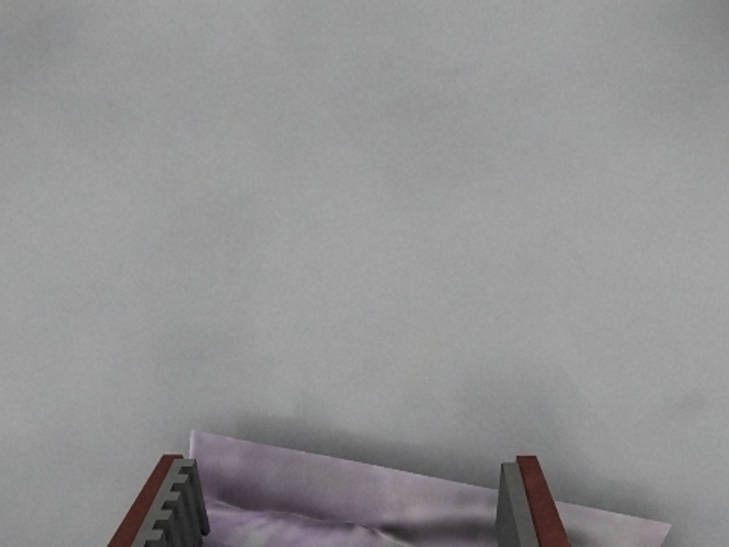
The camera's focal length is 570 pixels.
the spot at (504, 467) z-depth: 10.5 cm
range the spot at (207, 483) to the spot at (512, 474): 7.7 cm
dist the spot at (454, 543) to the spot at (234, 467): 5.6 cm
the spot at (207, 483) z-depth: 14.1 cm
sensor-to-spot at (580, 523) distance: 12.5 cm
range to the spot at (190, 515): 10.8 cm
